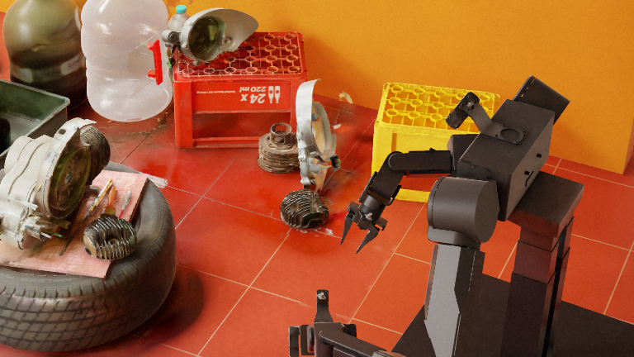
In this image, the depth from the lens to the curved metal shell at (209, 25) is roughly 13.9 feet.
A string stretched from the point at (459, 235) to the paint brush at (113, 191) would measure 4.3 feet.
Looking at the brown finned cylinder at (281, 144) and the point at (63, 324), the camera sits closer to the point at (63, 324).
